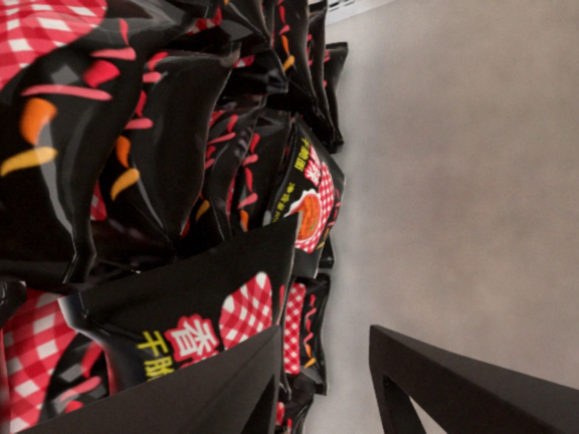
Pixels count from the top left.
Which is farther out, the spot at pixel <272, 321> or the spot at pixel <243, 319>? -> spot at pixel <272, 321>
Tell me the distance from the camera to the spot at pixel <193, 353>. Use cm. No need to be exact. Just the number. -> 11
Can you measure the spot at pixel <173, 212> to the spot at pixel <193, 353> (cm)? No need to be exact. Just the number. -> 7
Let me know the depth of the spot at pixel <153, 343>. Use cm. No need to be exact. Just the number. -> 10
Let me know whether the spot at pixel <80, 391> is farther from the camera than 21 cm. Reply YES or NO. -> NO.
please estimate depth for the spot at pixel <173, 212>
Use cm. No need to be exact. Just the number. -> 13
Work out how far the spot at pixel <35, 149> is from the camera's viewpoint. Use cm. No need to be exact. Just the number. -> 10
